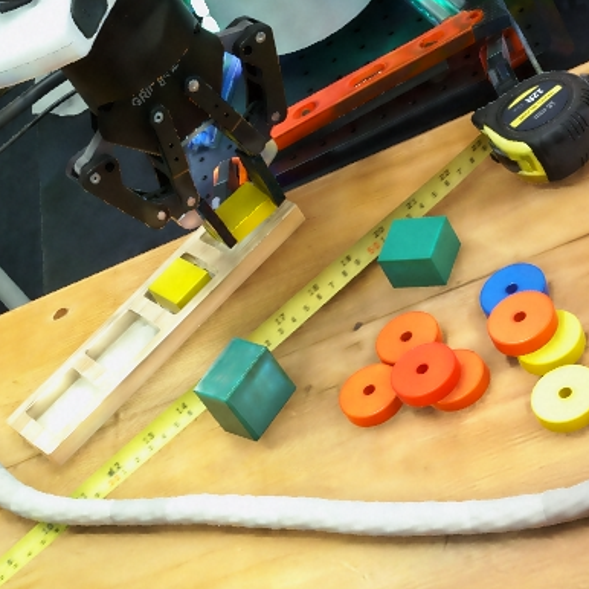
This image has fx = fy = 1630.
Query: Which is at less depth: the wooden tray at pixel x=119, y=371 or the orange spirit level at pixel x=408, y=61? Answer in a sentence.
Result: The closer one is the wooden tray.
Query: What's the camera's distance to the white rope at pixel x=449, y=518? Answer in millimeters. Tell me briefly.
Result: About 776 mm from the camera.
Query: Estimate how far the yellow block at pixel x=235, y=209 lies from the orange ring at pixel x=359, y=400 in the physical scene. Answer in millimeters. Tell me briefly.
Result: roughly 154 mm
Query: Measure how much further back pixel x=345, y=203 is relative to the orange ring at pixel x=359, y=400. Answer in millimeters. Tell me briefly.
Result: By about 134 mm.
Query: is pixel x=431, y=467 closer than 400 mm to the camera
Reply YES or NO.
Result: NO
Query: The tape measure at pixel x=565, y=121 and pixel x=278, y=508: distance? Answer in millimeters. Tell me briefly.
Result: About 267 mm.
